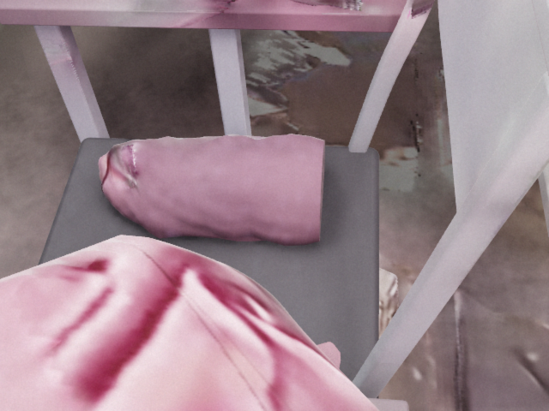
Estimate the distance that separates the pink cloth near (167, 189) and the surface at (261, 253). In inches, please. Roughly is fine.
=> 5 inches
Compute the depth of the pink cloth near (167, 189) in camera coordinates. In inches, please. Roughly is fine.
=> 29 inches
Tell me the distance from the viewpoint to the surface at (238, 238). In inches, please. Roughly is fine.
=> 30 inches
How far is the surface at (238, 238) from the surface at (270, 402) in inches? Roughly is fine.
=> 19 inches
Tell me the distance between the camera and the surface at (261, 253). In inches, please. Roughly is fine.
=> 30 inches
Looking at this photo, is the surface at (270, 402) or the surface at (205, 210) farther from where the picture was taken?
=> The surface at (205, 210)
